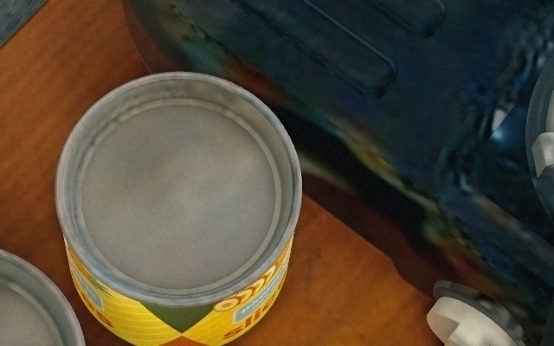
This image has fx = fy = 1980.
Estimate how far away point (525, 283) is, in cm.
53.9
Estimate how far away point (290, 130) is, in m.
0.556
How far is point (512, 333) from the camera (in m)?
0.547
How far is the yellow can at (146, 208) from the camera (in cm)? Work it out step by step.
Actual span ~ 6.5 cm
Edges: (56, 208), (300, 208)
Span in the image = 300 - 56 = 244 px
Depth = focal length * actual span / span in the image = 1980 * 6.5 / 244 = 52.7 cm
